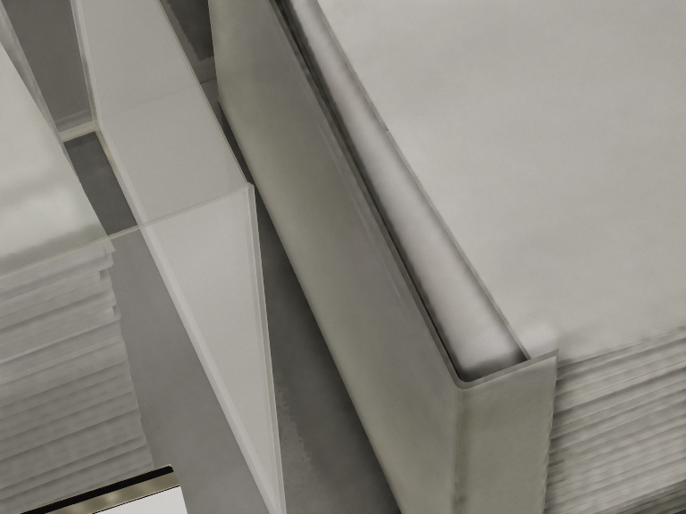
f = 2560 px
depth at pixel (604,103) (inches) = 22.3
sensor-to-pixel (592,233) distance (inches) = 21.6
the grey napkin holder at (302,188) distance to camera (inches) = 23.9
